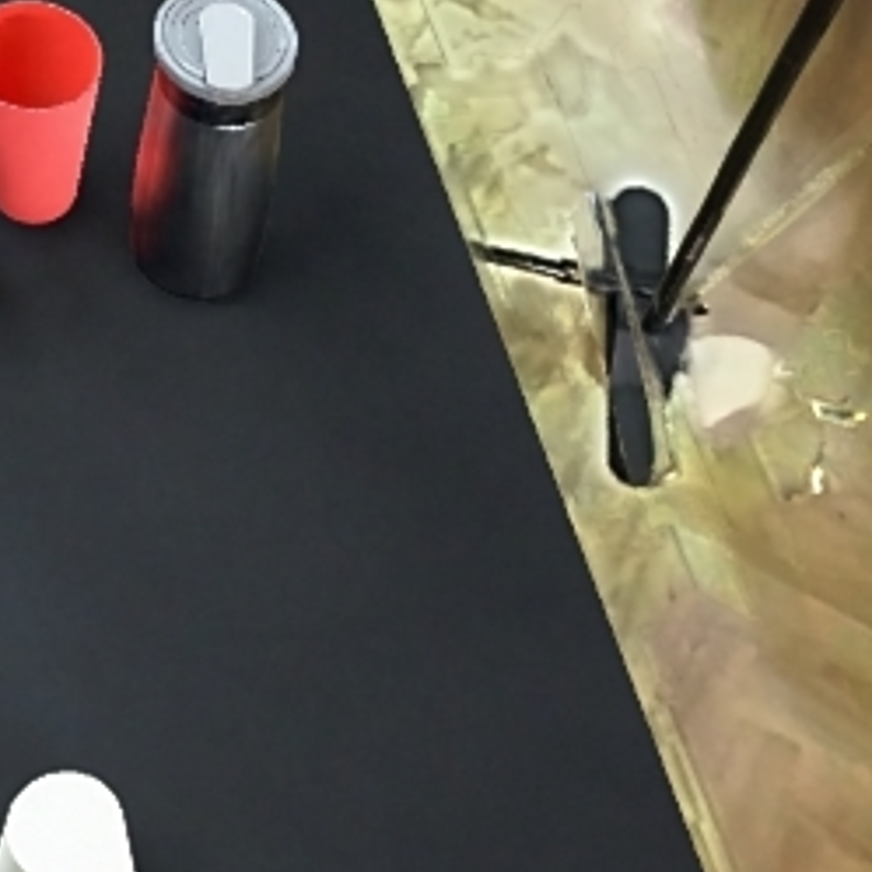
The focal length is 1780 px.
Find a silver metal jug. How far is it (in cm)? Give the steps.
Pixel: (180, 197)
Endpoints: (136, 175), (273, 198)
Size in the image = √((273 − 136)² + (198 − 175)²) = 139 px
Real size ≈ 9.1 cm
Distance from the camera = focal length × real size / size in the image = 1780 × 9.1 / 139 = 116.5 cm
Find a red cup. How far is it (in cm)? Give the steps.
Pixel: (47, 99)
Endpoints: (31, 0), (31, 224)
Size in the image = 224 − 0 = 224 px
Real size ≈ 15.9 cm
Distance from the camera = focal length × real size / size in the image = 1780 × 15.9 / 224 = 126.3 cm
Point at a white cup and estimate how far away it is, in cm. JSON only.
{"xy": [68, 824], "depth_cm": 94.0}
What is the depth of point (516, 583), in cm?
122.2
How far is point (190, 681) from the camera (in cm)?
114.4
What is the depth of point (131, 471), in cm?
119.7
